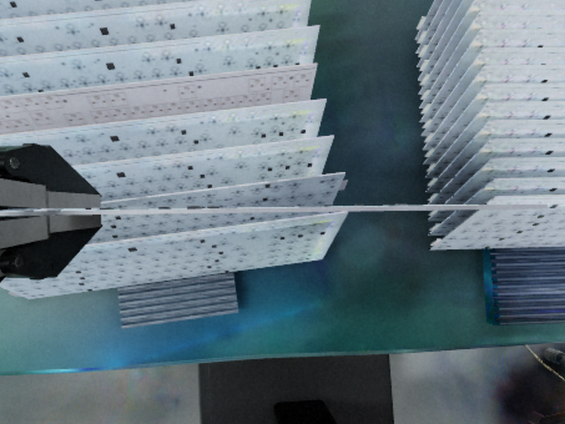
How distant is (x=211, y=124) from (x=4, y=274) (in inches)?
10.34

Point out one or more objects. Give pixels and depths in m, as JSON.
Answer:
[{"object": "white circuit board", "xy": [504, 206], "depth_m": 0.127}, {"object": "dark ribbed rack", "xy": [520, 301], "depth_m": 0.471}, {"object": "ribbed tray", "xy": [186, 299], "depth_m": 0.407}]

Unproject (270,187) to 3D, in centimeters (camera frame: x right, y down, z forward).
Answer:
(-1.6, -2.3, 33.0)

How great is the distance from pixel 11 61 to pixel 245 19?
23.2 centimetres

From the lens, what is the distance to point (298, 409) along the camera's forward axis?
893mm

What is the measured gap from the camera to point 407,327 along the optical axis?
46.7cm

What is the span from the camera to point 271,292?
1.448ft

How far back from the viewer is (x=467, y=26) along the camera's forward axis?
0.411 m

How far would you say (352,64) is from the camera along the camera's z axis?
1.626 ft

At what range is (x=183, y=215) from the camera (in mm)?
341

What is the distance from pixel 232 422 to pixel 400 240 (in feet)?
2.521

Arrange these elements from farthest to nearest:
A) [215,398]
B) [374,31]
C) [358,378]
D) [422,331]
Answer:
[358,378], [215,398], [374,31], [422,331]

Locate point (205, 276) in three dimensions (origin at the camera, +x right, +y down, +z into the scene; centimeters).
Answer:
(-10.1, 8.2, 40.7)

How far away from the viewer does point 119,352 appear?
1.313 ft

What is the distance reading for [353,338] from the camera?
453 millimetres

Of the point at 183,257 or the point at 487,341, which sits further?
the point at 487,341

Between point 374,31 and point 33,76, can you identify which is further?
point 374,31

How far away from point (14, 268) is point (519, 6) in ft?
1.662
